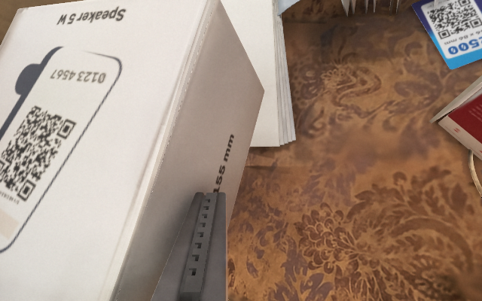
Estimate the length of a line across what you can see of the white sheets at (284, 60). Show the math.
Real size: about 13.4 cm
Edges: (280, 14), (292, 141)
Size in pixels = sqrt((292 - 280)^2 + (141 - 14)^2) = 128 px
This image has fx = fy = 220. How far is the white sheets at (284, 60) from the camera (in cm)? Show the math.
Distance = focal length * real size / size in pixels = 220 * 13.4 / 128 = 23.0 cm
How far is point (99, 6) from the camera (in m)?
0.09
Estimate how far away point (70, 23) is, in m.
0.10
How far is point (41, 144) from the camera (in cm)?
8.3
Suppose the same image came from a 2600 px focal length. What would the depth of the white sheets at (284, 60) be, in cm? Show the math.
Distance = focal length * real size / size in pixels = 2600 * 13.4 / 128 = 272.2 cm
